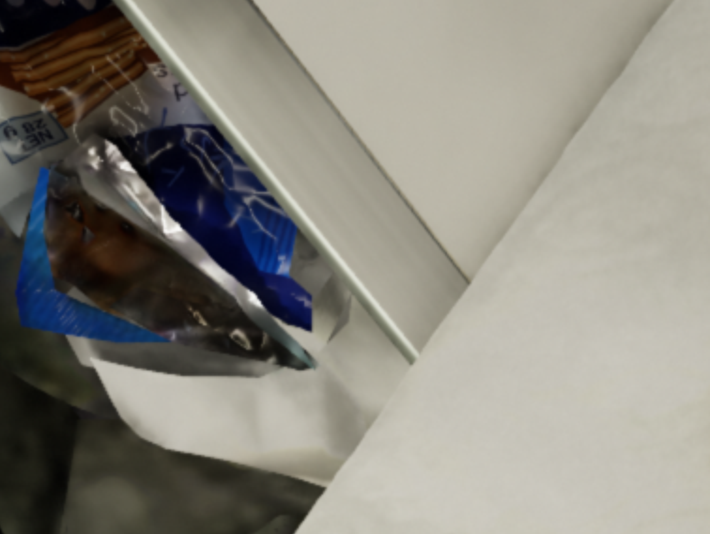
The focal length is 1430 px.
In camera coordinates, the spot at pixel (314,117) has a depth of 9.7 inches.
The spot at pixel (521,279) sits 10.2 inches from the camera.
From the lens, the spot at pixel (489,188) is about 10.0 inches away.
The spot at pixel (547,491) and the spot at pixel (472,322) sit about 1.5 inches from each other.
